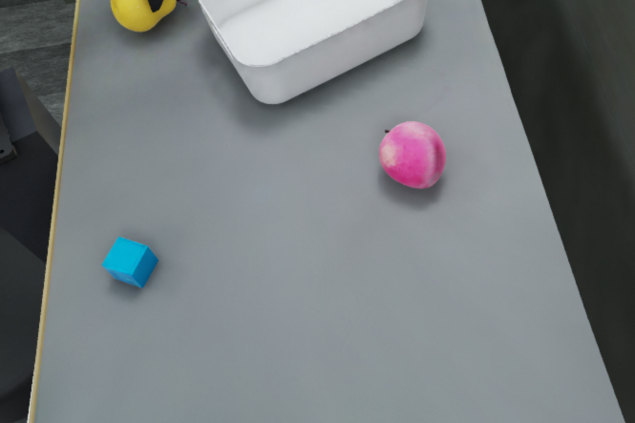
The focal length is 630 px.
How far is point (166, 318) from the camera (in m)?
0.717
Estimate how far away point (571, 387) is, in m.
0.628
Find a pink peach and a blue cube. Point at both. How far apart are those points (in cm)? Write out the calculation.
Pink peach: at (423, 149), depth ≈ 70.3 cm
Blue cube: at (132, 267), depth ≈ 70.8 cm
Difference in the image plane ≈ 35.1 cm
Depth difference = 70.8 − 70.3 = 0.5 cm
Total distance = √(difference in the image plane² + depth difference²) = √(35.1² + 0.5²) = 35.1 cm
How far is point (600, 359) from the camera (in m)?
0.637
